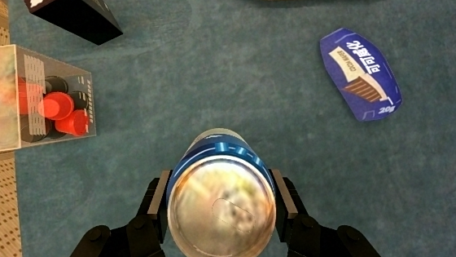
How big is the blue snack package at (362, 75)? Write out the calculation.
Real size: about 12.1 cm
Edges: (336, 31), (386, 115)
Size in pixels = sqrt((386 - 336)^2 + (115 - 31)^2) = 98 px
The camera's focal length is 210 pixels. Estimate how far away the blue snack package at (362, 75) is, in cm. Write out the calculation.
Depth = focal length * real size / size in pixels = 210 * 12.1 / 98 = 25.9 cm
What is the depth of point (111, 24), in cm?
24.6
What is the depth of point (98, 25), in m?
0.24
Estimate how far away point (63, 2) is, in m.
0.18
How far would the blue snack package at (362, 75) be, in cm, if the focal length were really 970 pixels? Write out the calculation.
Depth = focal length * real size / size in pixels = 970 * 12.1 / 98 = 119.8 cm
